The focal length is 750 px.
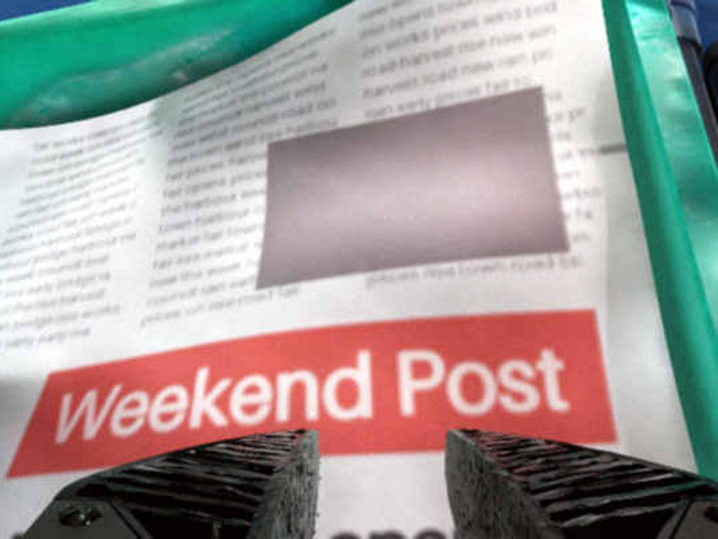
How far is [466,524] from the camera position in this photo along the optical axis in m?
0.114

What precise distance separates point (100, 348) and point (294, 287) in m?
0.065

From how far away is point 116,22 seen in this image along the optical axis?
0.272 m

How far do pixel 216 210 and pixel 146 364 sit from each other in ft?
0.183

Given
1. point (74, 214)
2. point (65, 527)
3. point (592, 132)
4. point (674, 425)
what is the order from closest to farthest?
point (65, 527) < point (674, 425) < point (592, 132) < point (74, 214)

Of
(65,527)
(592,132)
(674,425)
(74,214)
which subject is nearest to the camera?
(65,527)

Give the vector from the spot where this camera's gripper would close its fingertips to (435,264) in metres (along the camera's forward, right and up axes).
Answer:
(0.068, 0.017, 0.035)

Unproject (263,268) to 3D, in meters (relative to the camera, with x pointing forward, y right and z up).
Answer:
(0.221, -0.028, 0.000)

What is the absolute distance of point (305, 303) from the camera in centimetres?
20.6

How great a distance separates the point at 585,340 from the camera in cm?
19.0

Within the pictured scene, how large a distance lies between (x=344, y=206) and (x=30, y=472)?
4.52 inches

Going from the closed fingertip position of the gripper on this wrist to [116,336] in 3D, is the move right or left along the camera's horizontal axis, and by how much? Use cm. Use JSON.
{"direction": "left", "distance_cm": 7.8}

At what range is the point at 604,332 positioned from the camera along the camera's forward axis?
19.0cm

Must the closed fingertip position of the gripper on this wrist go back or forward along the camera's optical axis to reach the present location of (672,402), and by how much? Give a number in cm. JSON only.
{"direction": "forward", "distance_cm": 4.5}

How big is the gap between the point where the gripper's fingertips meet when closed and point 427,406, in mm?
53

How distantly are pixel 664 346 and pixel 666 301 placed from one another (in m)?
0.020

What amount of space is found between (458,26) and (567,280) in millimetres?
90

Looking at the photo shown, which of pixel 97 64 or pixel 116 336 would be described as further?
pixel 97 64

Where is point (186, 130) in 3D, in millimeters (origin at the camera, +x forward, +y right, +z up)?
(266, -61, 50)

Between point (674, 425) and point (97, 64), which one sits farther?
point (97, 64)

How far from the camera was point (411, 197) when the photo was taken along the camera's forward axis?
221 mm

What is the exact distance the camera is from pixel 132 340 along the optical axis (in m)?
0.223

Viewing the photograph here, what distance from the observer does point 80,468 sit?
19.7cm

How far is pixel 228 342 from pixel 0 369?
8.3cm

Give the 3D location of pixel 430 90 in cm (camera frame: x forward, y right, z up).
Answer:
(23.3, 2.2, 5.6)

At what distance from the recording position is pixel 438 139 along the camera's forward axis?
229mm

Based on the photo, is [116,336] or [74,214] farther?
[74,214]
